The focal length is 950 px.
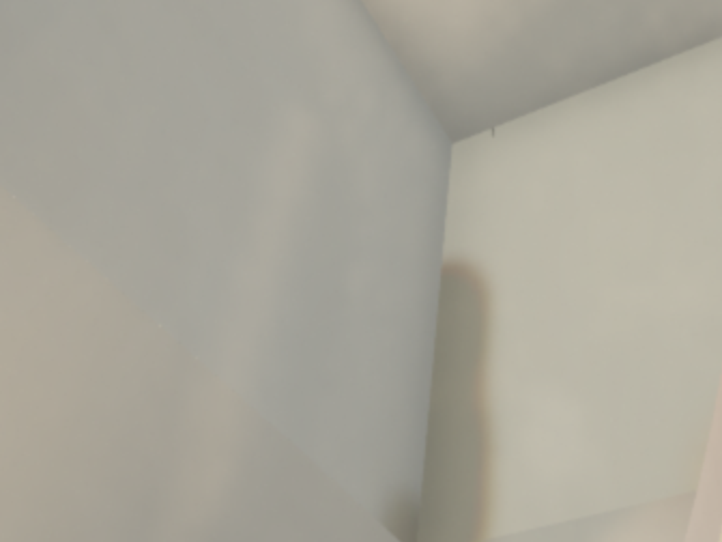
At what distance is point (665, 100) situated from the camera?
0.174 metres

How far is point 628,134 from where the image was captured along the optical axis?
0.567ft

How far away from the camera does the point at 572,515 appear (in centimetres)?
12.2

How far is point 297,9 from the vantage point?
15.9 cm

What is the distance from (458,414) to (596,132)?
0.066 metres

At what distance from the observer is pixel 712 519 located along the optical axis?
17mm

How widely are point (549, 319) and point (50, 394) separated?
85mm

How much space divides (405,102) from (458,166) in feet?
0.062

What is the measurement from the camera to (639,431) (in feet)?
0.411

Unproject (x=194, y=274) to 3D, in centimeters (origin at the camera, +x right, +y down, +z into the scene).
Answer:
(-1.9, 0.0, 11.2)

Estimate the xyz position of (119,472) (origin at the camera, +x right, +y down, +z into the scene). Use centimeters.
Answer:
(-2.3, 2.0, 9.4)

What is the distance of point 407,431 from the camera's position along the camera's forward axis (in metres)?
0.143

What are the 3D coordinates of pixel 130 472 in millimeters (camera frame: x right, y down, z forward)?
(-23, 20, 95)

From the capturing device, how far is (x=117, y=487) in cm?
9.3

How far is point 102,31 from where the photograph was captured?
0.113 meters

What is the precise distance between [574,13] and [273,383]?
10.3 cm
